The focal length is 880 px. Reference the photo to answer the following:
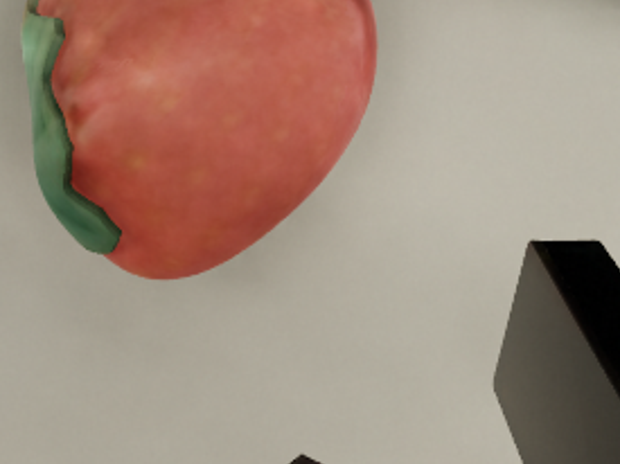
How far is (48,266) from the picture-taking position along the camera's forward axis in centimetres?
18.2

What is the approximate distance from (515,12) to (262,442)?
4.75 inches

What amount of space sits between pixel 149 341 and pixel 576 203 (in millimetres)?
95

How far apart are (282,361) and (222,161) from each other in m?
0.10

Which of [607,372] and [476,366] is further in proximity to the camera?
[476,366]

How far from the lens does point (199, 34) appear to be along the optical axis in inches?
4.45

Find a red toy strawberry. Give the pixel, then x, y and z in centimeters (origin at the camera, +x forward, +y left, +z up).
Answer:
(174, 43), at (11.2, 1.8, 2.4)

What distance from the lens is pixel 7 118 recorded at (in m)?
0.16

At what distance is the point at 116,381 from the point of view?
0.671ft

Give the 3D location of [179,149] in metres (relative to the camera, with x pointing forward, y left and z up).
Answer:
(0.114, 0.017, 0.011)

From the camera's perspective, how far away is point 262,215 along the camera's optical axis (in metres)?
0.12

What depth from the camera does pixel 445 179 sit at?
0.590 feet

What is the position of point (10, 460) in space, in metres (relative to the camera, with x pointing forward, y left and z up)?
(0.218, 0.077, -0.059)

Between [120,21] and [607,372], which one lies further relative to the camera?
[120,21]

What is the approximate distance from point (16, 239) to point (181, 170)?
76 millimetres

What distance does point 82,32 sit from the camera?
0.12 metres

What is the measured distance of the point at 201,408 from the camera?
21.3 cm
